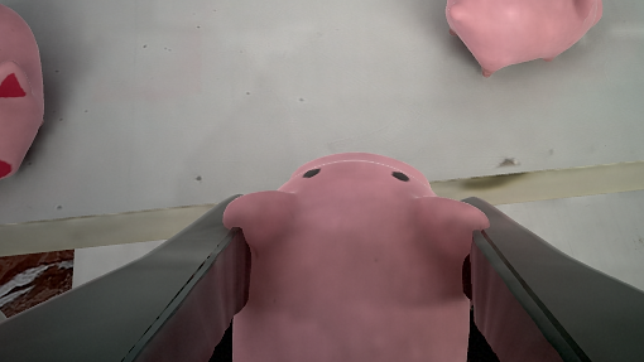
**Is it a move to the right to line the TCP up with the pink toy located at column 544, row 11?**
Yes.

**Determine if the end effector, advanced 3 inches along its pointing direction, would still be short of the pink toy located at column 544, row 11.**
Yes.

